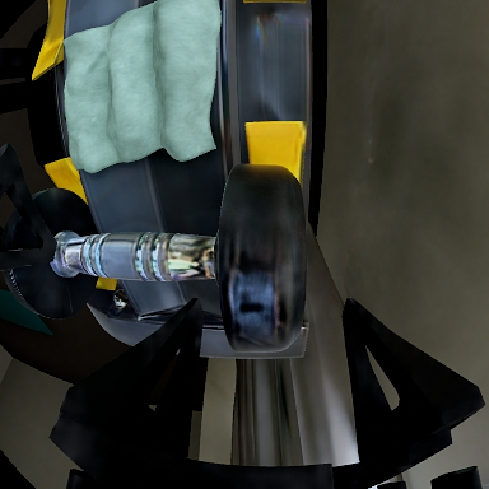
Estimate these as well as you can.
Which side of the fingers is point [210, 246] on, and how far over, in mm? It comes to 35 mm left.
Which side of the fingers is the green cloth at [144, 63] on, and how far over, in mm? It comes to 80 mm left.
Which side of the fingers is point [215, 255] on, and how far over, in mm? It comes to 30 mm left.
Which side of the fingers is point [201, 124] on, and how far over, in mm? It comes to 42 mm left.
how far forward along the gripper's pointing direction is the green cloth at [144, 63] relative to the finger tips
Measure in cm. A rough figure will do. 7 cm along the approach axis.
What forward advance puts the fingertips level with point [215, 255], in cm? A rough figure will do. Roughly 2 cm.
